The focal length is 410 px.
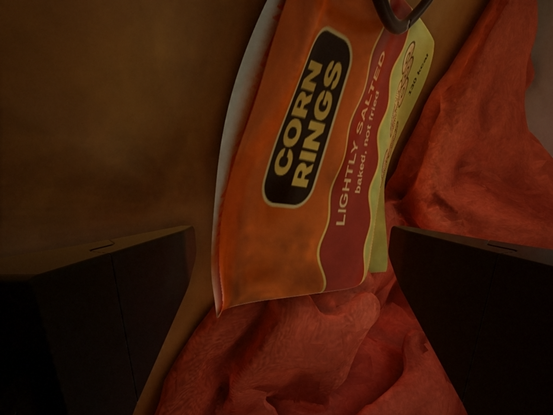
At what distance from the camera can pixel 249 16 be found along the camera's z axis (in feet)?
0.396

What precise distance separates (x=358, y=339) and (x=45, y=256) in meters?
0.157

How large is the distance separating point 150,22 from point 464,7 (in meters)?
0.199

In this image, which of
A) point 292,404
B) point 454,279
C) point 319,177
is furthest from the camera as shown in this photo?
point 292,404

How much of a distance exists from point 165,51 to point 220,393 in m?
0.171

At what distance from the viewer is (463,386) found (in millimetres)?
89

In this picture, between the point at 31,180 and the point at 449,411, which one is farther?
the point at 449,411

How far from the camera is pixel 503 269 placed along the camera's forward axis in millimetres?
74

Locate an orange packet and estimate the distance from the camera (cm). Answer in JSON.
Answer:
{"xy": [328, 212], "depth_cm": 15.7}

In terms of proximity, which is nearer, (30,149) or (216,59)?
(30,149)

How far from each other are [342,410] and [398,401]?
3.3 cm

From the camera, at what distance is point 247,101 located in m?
0.119

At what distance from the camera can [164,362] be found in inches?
6.81

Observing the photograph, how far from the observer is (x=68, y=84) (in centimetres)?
9.2

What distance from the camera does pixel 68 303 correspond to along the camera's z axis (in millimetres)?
64

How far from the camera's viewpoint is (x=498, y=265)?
75mm

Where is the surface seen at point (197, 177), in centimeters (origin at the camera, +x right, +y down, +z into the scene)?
(-2.6, -1.0, 13.6)

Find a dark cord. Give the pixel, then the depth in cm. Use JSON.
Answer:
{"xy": [384, 17], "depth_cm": 11.9}

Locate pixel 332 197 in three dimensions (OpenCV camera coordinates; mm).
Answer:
(21, -4, 156)
